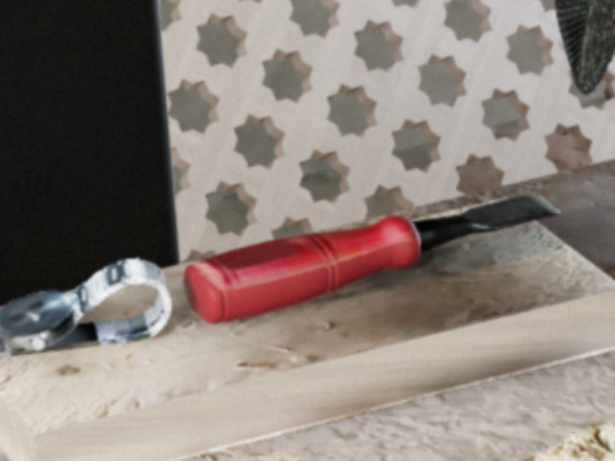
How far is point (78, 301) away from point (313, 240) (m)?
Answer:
0.12
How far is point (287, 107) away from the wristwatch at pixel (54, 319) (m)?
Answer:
1.53
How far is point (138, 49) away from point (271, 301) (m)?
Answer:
0.42
